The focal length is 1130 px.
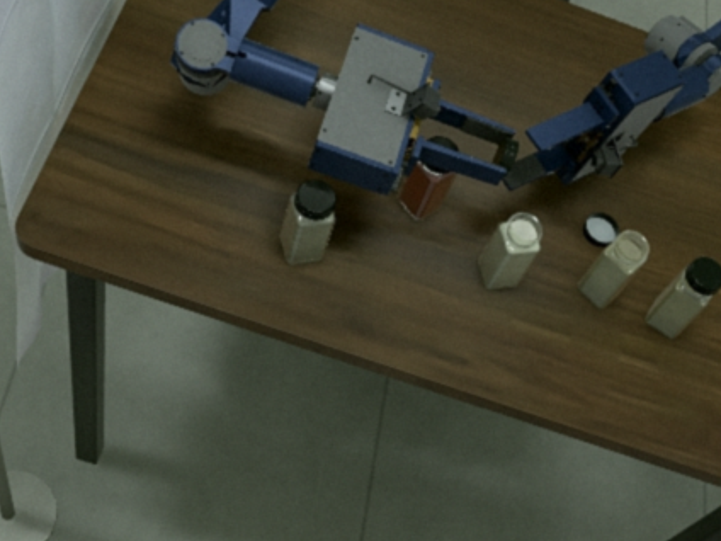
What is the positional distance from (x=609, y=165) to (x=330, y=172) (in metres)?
0.293

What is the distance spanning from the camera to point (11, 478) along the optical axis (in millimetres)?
1760

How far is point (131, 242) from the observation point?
1.171m

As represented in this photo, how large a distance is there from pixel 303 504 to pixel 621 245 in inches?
33.50

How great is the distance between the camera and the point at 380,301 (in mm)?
1194

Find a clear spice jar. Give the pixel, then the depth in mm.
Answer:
(509, 269), 1189 mm

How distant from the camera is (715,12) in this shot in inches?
102.15

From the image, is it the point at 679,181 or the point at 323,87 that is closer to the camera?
the point at 323,87

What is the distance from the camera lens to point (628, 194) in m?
1.330

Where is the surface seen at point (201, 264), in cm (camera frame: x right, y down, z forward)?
(-16.2, -0.6, 117.4)

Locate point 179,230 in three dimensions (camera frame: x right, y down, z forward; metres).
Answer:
(-0.187, -0.041, 1.188)

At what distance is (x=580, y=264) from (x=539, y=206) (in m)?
0.084

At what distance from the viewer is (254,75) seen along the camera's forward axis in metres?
1.096

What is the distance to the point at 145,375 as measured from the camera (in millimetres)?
1895

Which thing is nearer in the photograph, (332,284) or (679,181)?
(332,284)

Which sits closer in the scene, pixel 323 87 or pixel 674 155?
pixel 323 87

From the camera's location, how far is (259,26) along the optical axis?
1.341 meters

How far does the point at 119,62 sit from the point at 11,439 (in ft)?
2.535
